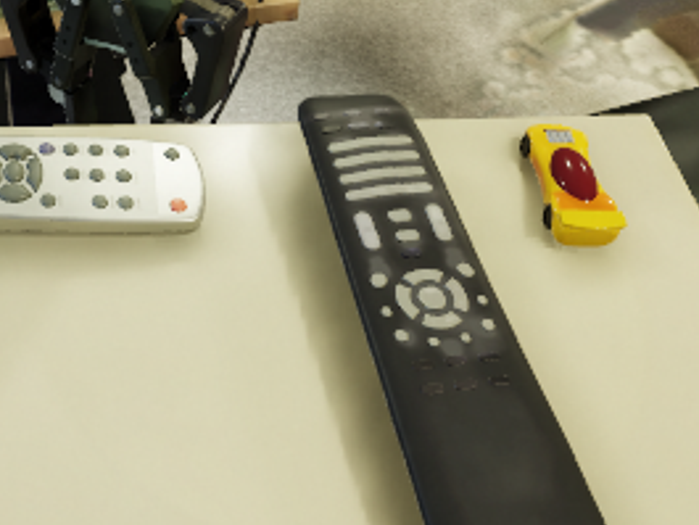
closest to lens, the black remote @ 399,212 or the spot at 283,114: black remote @ 399,212
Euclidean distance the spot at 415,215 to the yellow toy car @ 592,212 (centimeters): 8.4
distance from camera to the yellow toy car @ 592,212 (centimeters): 45.0
